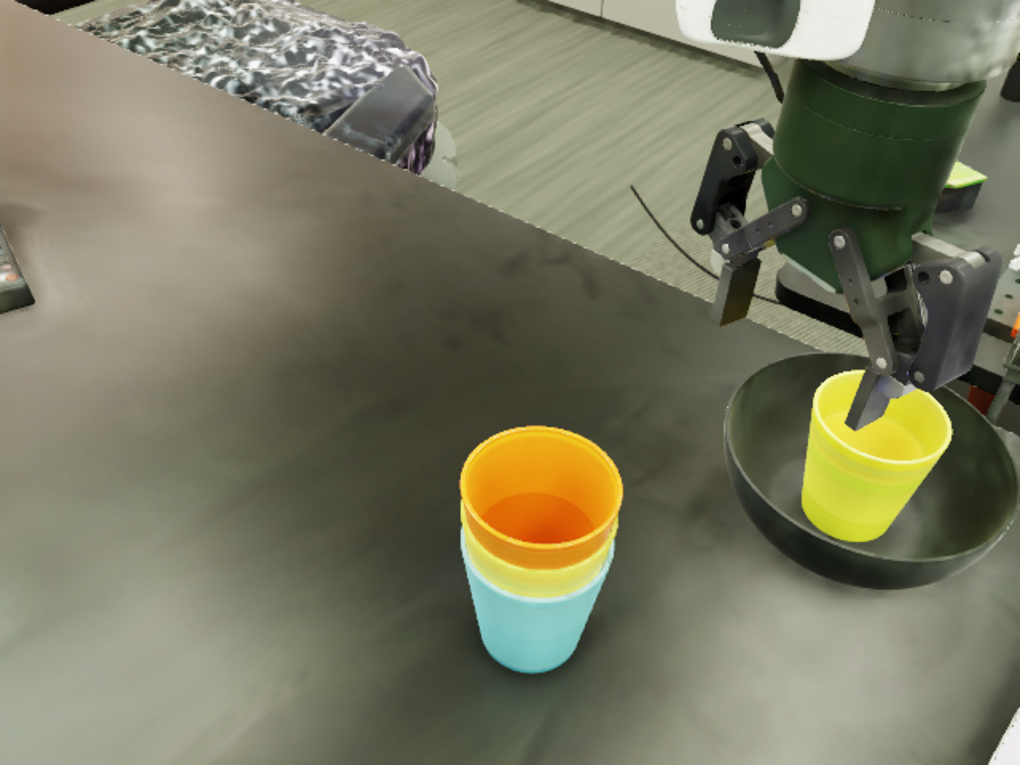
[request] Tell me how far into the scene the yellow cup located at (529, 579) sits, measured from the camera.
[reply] Roughly 467 mm
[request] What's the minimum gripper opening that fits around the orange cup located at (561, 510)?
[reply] Roughly 76 mm
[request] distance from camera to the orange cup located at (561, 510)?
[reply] Roughly 530 mm
